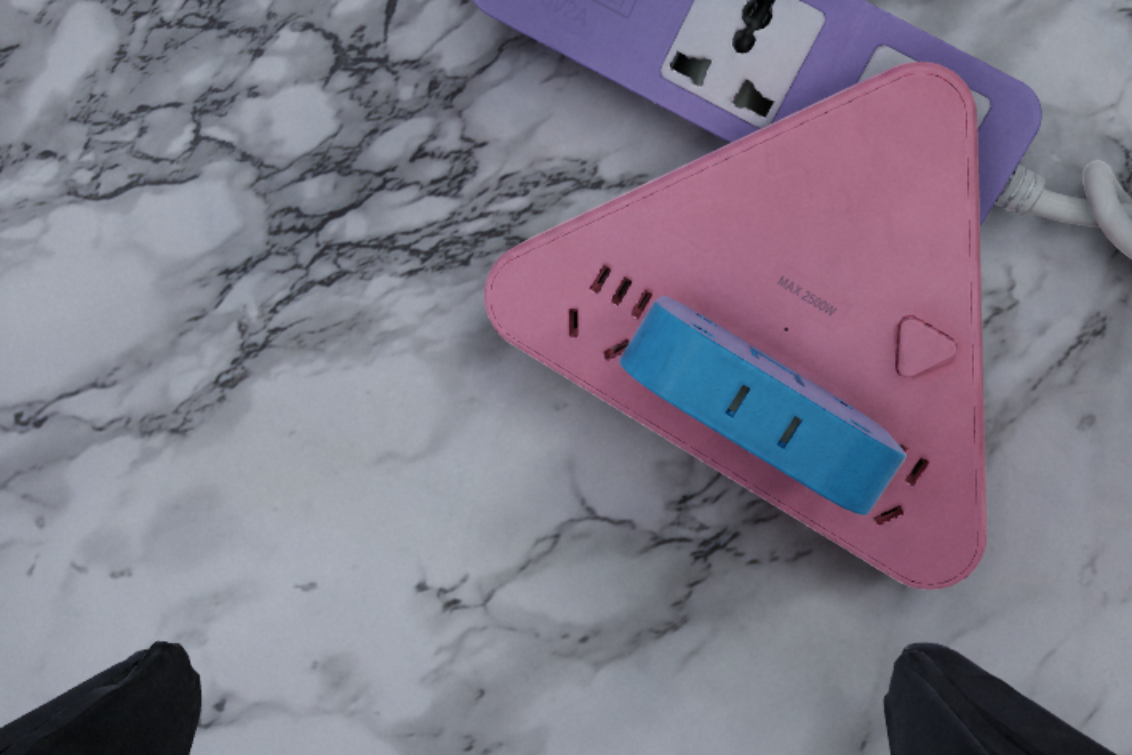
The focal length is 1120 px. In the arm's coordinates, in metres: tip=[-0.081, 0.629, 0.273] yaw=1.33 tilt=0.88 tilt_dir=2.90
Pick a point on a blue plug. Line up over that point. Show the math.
Blue plug: pixel (776, 405)
Going straight down, the gripper lands at: (579, 557)
Offset right in the picture ~ 0.044 m
Offset up in the picture ~ 0.034 m
Picture right, in the arm's axes = (cos(yaw), sin(yaw)) = (cos(1.33), sin(1.33)) = (0.238, 0.971)
Picture up, in the arm's axes = (-sin(yaw), cos(yaw)) = (-0.971, 0.238)
Move = offset right * picture right + offset up * picture up = 0.044 * (0.238, 0.971) + 0.034 * (-0.971, 0.238) = (-0.023, 0.051) m
New position = tip + move = (-0.081, 0.629) + (-0.023, 0.051) = (-0.104, 0.680) m
Length of the move = sqrt((-0.023)**2 + 0.051**2) = 0.056 m
Already lined up (within 0.02 m)? 0.056 >= 0.02, so no
